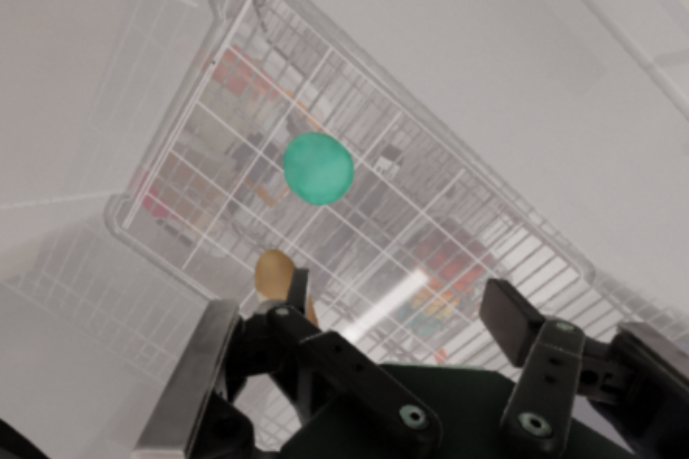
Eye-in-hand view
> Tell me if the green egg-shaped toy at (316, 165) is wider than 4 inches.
No.
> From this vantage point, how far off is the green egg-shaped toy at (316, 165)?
Around 11.8 inches.
